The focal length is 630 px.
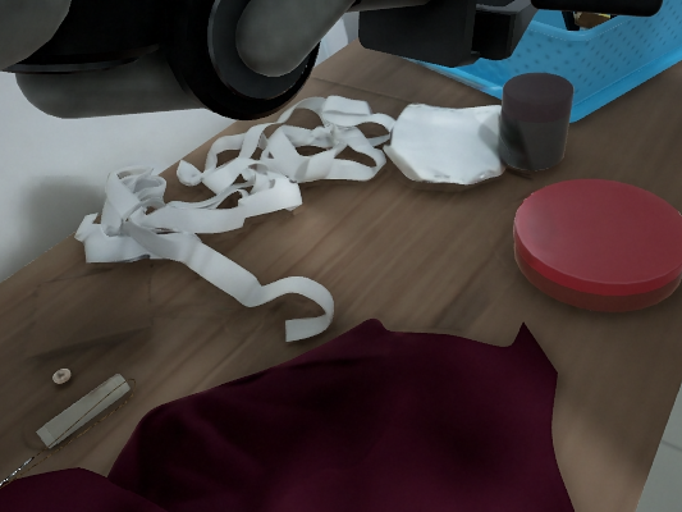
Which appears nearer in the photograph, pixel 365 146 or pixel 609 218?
pixel 609 218

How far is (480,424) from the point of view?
0.33 metres

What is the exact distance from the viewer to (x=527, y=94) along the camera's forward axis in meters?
0.48

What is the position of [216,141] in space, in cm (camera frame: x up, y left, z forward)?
(10.4, 11.3, 57.6)

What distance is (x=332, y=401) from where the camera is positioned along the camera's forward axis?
13.27 inches

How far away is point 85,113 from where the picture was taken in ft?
0.64

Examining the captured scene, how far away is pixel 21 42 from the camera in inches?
5.28

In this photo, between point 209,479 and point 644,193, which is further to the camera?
point 644,193

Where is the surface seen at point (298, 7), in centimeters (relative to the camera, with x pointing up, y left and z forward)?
(7.6, 1.3, 19.4)

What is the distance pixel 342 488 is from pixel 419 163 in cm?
28.9

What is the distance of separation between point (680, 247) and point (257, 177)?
0.31 meters

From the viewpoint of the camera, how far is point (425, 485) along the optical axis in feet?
0.90

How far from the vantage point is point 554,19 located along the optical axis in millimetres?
721

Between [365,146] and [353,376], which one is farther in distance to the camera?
[365,146]

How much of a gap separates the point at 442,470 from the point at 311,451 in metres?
0.06

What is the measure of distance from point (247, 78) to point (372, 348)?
21.8 cm

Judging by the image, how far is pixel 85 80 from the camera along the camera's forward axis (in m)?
0.19
